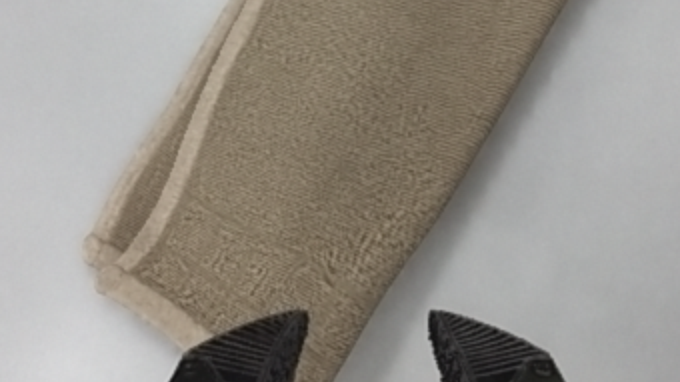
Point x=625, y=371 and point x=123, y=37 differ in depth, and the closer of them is point x=625, y=371.
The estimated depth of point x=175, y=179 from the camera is 32.1 centimeters.
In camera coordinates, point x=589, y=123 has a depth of 25.6 centimeters.
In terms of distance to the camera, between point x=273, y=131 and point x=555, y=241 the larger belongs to point x=273, y=131.
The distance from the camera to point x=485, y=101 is 26.0 centimeters.
